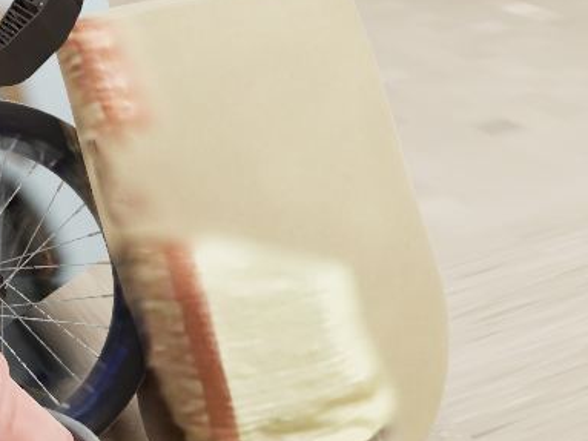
Question: Give the 3D distance separating the yellowish flat slab at pixel (211,116) and the surface at (134,122). (in m) Leave out the unit.
Answer: 0.10

Question: Depth estimate for the yellowish flat slab at pixel (211,116), please. (in m) Leave out the unit.
Answer: 1.50

Question: Would you say the surface at (134,122) sits under 0.63 m away from the camera? Reply YES or NO.
Answer: NO

Question: Tell me the distance from the viewpoint to the surface at (235,229). (in m) Leave out the unit.
Answer: 1.48

Question: How much is the distance from the surface at (235,229) to the surface at (125,45)? (in m) Leave out the unit.
Answer: 0.27

Question: What is the depth value of the surface at (197,328)? (in m) Leave out the unit.
Answer: 1.48

